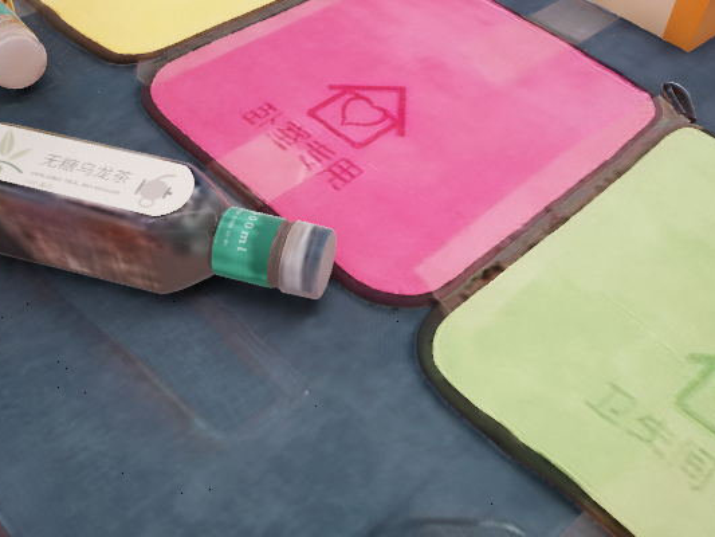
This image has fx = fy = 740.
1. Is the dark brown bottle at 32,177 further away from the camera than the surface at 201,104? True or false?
false
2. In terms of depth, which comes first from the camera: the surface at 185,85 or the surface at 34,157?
surface at 34,157
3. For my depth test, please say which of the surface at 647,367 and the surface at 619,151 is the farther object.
surface at 619,151
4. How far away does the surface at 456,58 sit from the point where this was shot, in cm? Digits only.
56.7
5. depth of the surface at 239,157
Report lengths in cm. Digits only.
48.5
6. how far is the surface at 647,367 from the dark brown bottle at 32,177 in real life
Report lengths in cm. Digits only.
33.7
